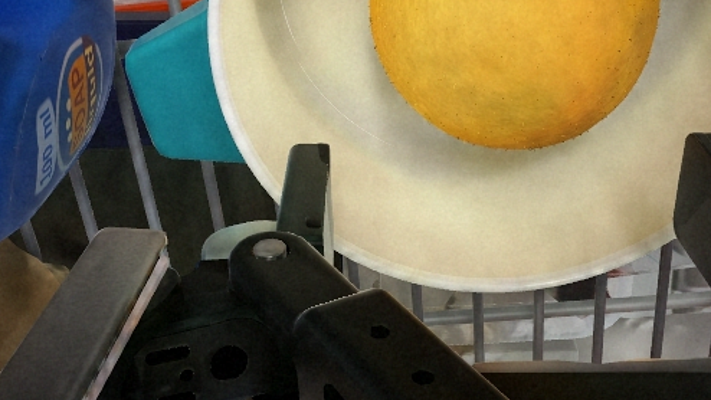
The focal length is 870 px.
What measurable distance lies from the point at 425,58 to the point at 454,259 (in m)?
0.057

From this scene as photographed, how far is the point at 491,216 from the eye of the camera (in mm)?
230

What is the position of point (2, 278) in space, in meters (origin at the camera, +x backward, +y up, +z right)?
(-0.257, -0.023, -0.105)

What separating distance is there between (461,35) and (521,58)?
0.013m

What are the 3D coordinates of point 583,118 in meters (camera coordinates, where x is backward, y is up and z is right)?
(-0.182, 0.017, 0.048)

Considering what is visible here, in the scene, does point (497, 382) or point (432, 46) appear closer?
point (497, 382)

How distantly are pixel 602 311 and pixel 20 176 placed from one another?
0.190 meters

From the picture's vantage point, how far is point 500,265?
0.695 feet

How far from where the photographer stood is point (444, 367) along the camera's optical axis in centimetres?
9.1

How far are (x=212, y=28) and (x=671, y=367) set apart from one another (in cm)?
11.0

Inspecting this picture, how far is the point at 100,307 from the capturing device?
0.102 m

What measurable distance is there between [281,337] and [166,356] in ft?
0.062

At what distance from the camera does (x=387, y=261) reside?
205mm

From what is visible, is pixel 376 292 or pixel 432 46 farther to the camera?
pixel 432 46

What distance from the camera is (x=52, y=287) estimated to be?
0.273 metres

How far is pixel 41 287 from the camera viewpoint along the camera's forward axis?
10.55 inches

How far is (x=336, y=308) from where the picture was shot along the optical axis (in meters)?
0.101

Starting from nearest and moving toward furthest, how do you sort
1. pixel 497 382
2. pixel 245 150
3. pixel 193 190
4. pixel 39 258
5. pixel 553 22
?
pixel 497 382 → pixel 553 22 → pixel 245 150 → pixel 39 258 → pixel 193 190

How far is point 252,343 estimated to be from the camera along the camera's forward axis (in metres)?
0.121

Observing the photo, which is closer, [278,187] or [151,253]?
[151,253]

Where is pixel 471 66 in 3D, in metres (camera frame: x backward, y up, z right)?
(-0.172, 0.026, 0.023)

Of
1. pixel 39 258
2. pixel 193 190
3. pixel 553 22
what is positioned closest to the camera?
pixel 553 22

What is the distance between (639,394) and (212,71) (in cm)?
11.2
